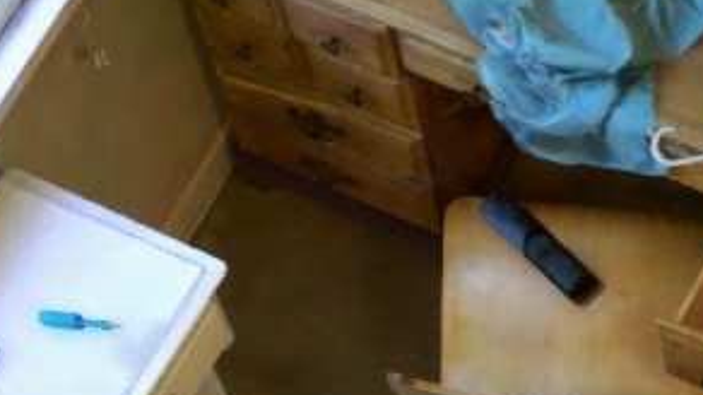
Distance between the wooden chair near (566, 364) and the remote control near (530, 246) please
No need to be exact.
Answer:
About 0.2 metres
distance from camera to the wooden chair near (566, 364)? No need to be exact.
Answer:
About 4.8 metres
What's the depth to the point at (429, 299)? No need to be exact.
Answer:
About 5.3 metres
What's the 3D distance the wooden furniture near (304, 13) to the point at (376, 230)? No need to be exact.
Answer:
About 0.7 metres
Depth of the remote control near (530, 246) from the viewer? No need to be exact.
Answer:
About 4.8 metres
